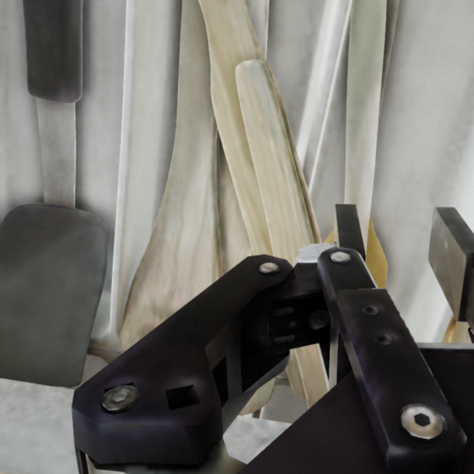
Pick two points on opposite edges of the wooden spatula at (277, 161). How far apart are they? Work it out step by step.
Real size ≈ 2.0 cm
Endpoints: (254, 167), (293, 158)
Apparent size = √((293 − 254)² + (167 − 158)²) = 40 px
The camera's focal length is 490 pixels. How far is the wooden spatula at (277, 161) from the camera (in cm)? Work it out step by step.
Depth = focal length × real size / apparent size = 490 × 2.0 / 40 = 24.5 cm
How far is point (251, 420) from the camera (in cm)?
21.0
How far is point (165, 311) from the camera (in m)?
0.28
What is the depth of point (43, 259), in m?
0.29
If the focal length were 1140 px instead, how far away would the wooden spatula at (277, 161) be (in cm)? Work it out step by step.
Depth = focal length × real size / apparent size = 1140 × 2.0 / 40 = 57.0 cm
